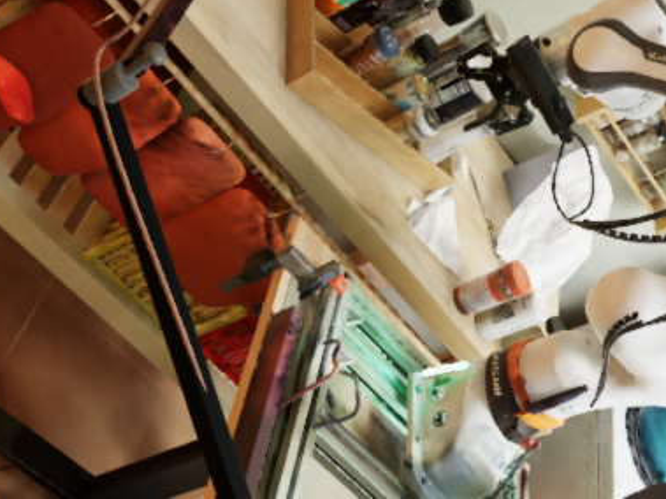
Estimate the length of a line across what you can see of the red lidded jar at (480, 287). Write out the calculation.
Actual size ≈ 5.2 cm
Edges: (476, 277), (488, 308)
Apparent size = √((488 - 476)² + (308 - 277)²) = 33 px
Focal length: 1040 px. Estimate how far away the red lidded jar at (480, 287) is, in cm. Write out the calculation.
Distance from the camera = focal length × actual size / apparent size = 1040 × 5.2 / 33 = 163.9 cm
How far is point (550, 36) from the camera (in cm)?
147.6
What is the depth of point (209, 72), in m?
1.41
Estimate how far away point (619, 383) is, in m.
1.35
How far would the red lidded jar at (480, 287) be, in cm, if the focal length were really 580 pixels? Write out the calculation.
Distance from the camera = focal length × actual size / apparent size = 580 × 5.2 / 33 = 91.4 cm
